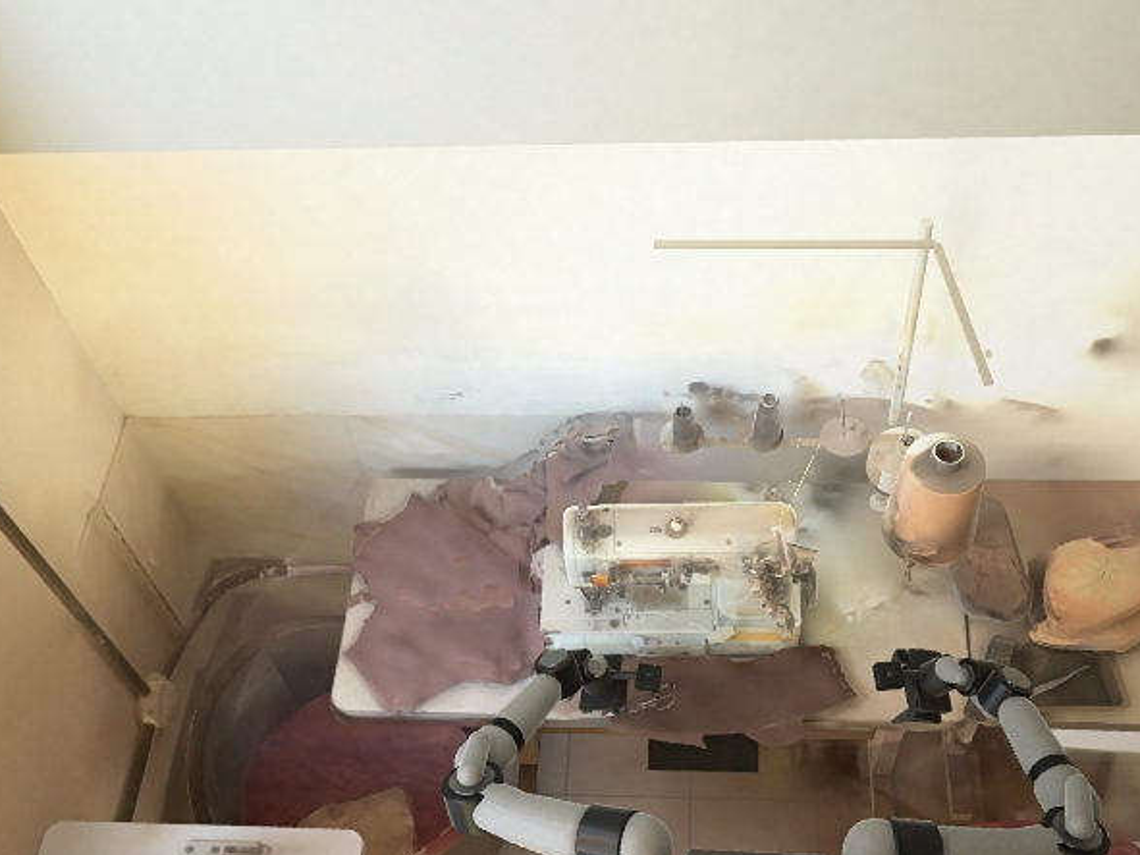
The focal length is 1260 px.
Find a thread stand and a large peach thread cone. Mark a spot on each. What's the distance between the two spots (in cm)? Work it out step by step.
Thread stand: pixel (892, 244), depth ≈ 190.8 cm
Large peach thread cone: pixel (932, 477), depth ≈ 200.7 cm
Gap in the image plane ≈ 35.9 cm
Depth gap = 200.7 − 190.8 = 9.9 cm
Straight-line distance = √(gap in the image plane² + depth gap²) = √(35.9² + 9.9²) = 37.2 cm
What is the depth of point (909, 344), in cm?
210.4
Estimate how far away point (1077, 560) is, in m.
2.225
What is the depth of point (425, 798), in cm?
285.9
